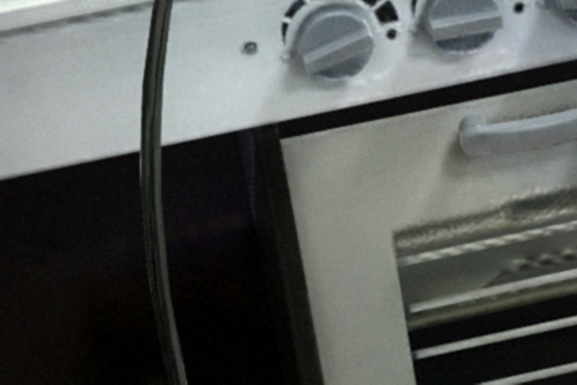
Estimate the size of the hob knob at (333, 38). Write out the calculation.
Physical size ~ 4.1 cm
Edge pixels: (320, 6), (349, 78)
Size in the image = sqrt((349 - 320)**2 + (78 - 6)**2) = 78 px
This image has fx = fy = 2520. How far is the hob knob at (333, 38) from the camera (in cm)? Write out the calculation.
Depth = focal length * physical size / size in the image = 2520 * 4.1 / 78 = 132.5 cm
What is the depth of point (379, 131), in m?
1.38
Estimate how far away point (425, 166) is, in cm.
138.9
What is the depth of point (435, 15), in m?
1.34
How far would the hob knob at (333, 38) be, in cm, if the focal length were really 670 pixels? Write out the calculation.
Depth = focal length * physical size / size in the image = 670 * 4.1 / 78 = 35.2 cm
